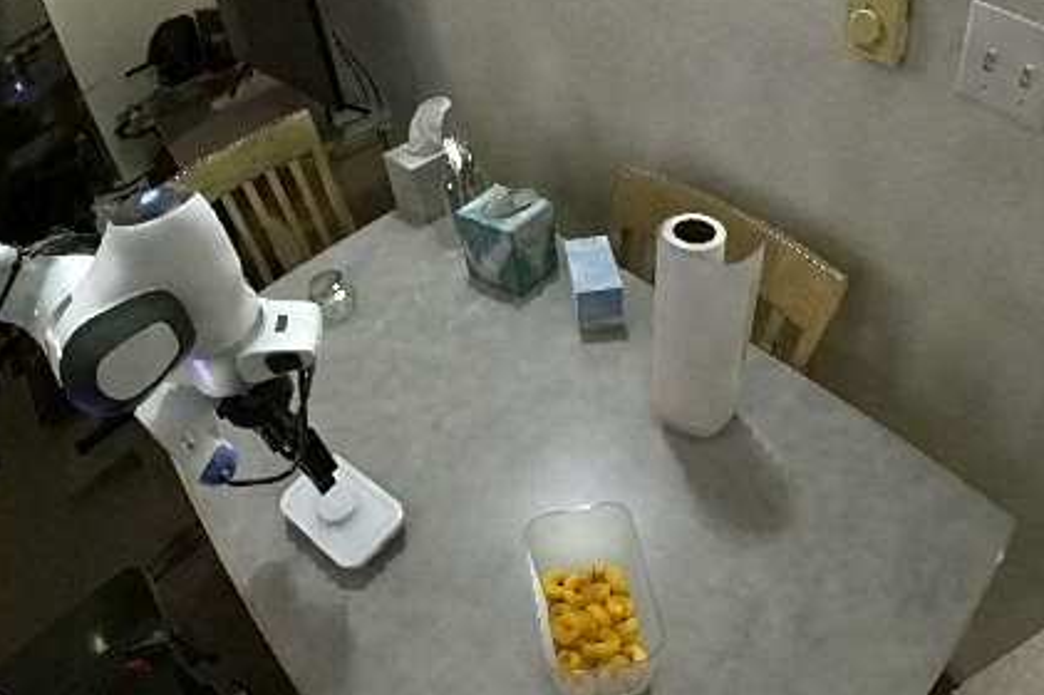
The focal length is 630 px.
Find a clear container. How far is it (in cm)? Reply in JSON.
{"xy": [556, 542], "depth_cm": 60.3}
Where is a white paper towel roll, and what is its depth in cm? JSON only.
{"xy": [717, 323], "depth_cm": 63.1}
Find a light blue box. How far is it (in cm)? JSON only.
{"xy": [596, 284], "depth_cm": 87.6}
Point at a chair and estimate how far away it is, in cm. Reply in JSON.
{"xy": [296, 132], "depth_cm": 137.4}
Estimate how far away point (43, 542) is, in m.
1.67
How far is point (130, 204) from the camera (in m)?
0.39
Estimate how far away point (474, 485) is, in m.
0.77
